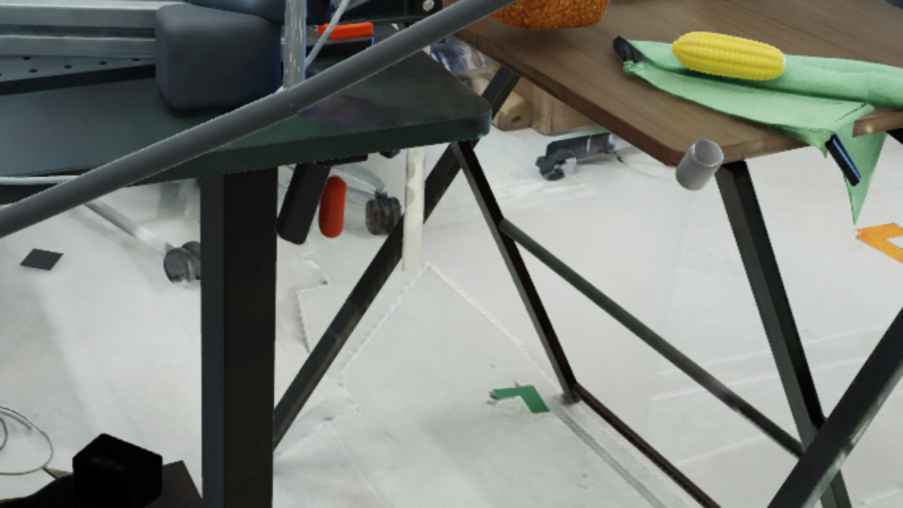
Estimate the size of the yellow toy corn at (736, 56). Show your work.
Real size: about 9.4 cm
Edges: (671, 47), (785, 64)
Apparent size = sqrt((785 - 671)^2 + (64 - 47)^2) = 115 px
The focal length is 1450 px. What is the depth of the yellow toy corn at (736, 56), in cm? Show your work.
Depth = focal length * real size / apparent size = 1450 * 9.4 / 115 = 118.5 cm
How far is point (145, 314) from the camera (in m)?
2.177
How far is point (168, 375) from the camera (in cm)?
203.2
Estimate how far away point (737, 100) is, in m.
1.191
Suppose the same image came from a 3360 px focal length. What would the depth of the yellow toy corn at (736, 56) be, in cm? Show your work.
Depth = focal length * real size / apparent size = 3360 * 9.4 / 115 = 274.6 cm
